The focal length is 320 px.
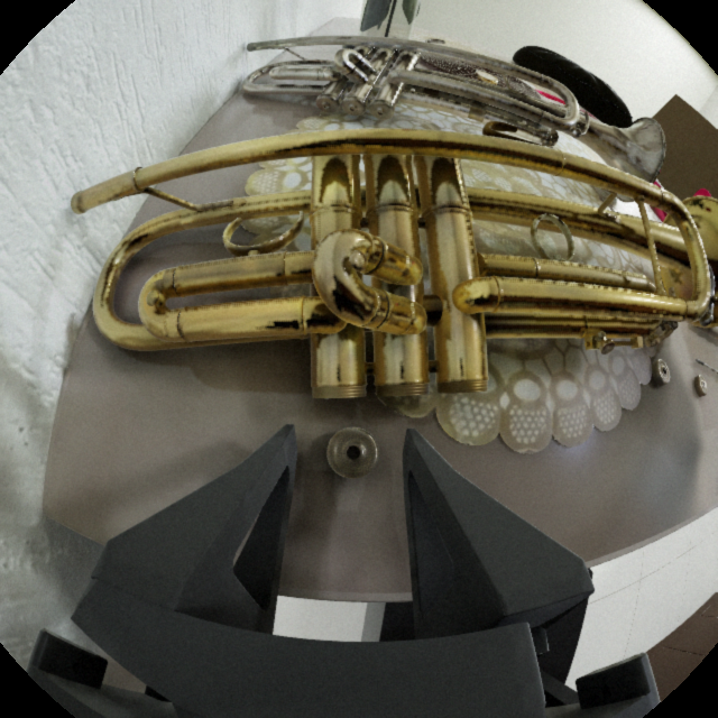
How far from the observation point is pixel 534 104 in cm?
21.9

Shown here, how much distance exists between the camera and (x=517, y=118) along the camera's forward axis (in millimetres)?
206

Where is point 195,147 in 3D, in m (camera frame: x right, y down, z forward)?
(-0.139, -0.180, 0.201)

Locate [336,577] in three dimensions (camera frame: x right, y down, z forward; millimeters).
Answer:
(-9, 90, 108)

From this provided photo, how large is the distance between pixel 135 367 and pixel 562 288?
0.193m

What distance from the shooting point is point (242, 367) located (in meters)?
0.137

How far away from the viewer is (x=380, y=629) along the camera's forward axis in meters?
0.498

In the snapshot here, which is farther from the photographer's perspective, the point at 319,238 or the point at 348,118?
the point at 348,118

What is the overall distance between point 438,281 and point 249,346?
0.291ft

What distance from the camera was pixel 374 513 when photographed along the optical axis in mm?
120

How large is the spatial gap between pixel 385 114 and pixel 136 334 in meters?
0.258

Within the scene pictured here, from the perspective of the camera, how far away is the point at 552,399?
0.147 metres

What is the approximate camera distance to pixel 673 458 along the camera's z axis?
14.4cm

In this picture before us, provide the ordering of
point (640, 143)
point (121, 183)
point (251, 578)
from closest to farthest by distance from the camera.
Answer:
point (251, 578) < point (121, 183) < point (640, 143)

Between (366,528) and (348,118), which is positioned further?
(348,118)

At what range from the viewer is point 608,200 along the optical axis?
0.123 m

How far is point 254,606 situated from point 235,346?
11.1cm
